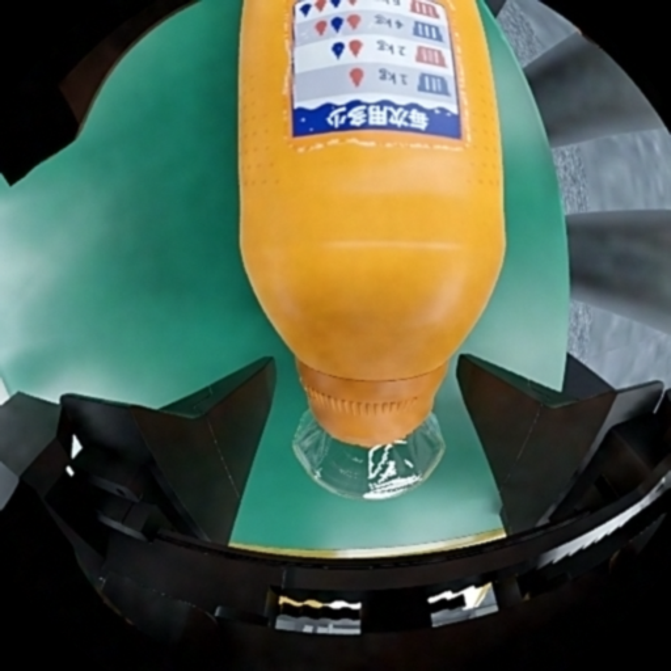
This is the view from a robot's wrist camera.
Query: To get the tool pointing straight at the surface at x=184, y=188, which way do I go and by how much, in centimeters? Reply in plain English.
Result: 9.6 centimetres left and 8.2 centimetres up in the gripper's own frame.
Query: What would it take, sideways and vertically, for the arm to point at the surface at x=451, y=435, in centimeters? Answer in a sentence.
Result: I'd say 5.6 centimetres right and 5.9 centimetres down.
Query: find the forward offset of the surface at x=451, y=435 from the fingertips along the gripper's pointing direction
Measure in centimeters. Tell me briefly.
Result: Around 2.0 centimetres forward.
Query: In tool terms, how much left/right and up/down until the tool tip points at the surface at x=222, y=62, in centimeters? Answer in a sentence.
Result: 7.7 centimetres left and 15.9 centimetres up should do it.
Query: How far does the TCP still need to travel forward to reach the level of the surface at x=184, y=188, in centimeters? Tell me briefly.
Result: 4.1 centimetres along the approach axis.
